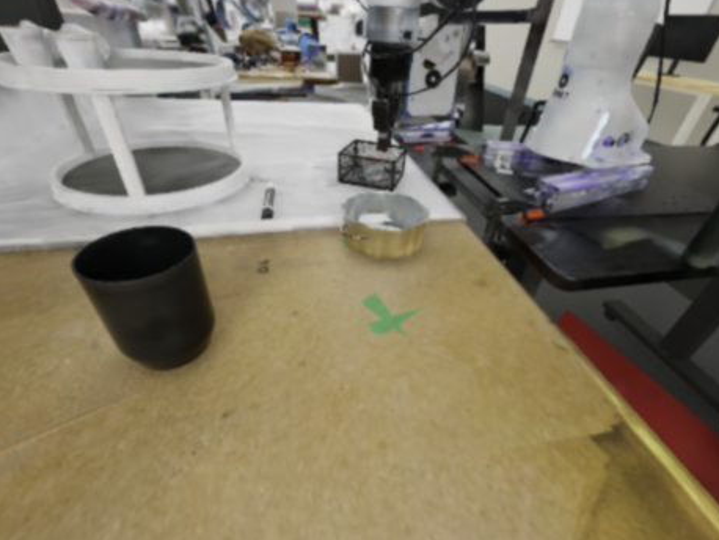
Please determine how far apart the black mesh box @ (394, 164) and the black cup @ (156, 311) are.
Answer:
47.4 centimeters
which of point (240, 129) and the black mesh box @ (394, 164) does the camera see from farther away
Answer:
point (240, 129)
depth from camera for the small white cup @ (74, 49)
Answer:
45.3 centimeters
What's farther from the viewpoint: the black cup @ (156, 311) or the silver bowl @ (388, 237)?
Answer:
the silver bowl
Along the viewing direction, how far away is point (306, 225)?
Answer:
51.8 centimeters
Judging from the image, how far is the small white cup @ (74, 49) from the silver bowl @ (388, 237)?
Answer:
45.4 centimeters
